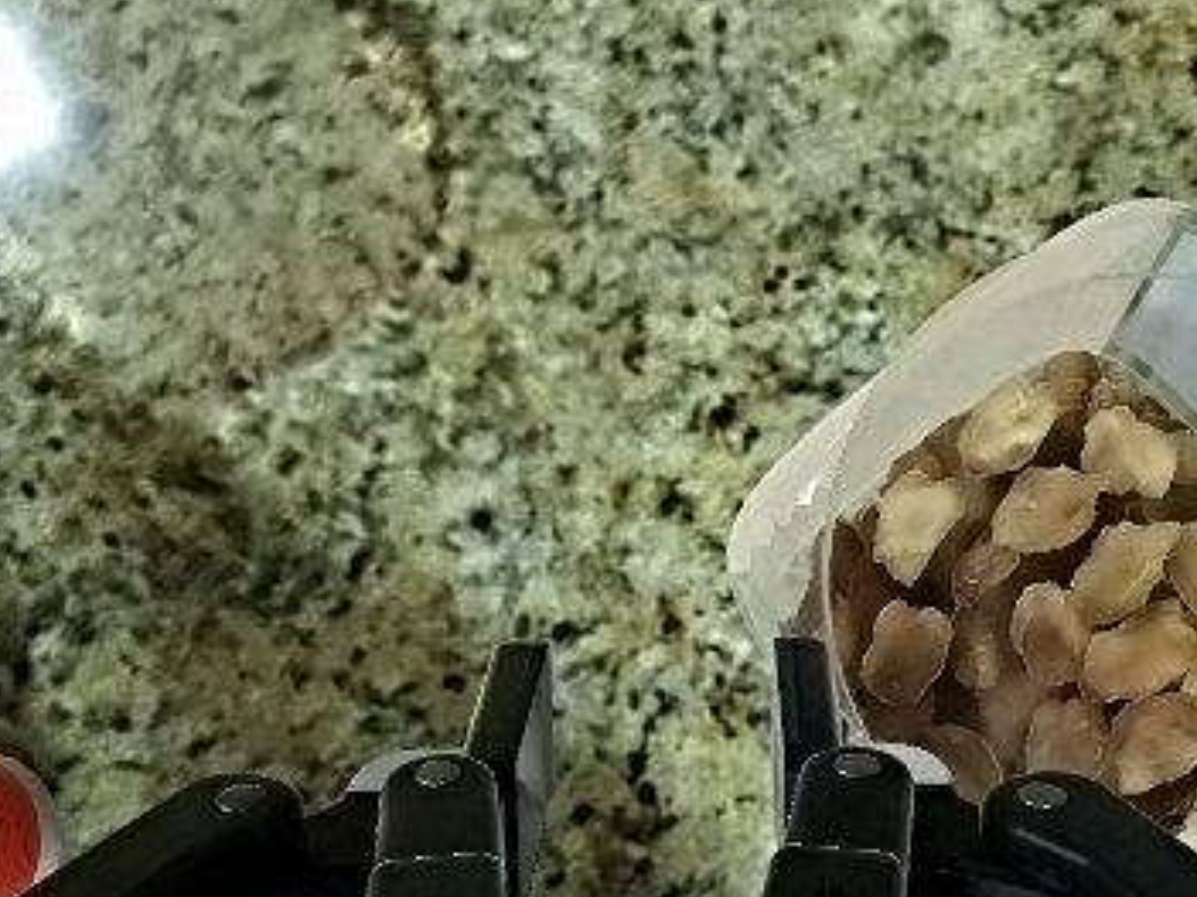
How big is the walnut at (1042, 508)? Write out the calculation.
Real size ≈ 2.1 cm
Endpoints: (1002, 501), (1094, 519)
Apparent size = √((1094 - 1002)² + (519 - 501)²) = 94 px
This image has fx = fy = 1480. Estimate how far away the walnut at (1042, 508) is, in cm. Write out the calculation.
Depth = focal length × real size / apparent size = 1480 × 2.1 / 94 = 33.1 cm
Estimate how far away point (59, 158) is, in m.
0.444
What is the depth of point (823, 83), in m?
0.422
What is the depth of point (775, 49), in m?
0.425
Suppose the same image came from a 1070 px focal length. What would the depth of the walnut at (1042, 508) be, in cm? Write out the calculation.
Depth = focal length × real size / apparent size = 1070 × 2.1 / 94 = 23.9 cm
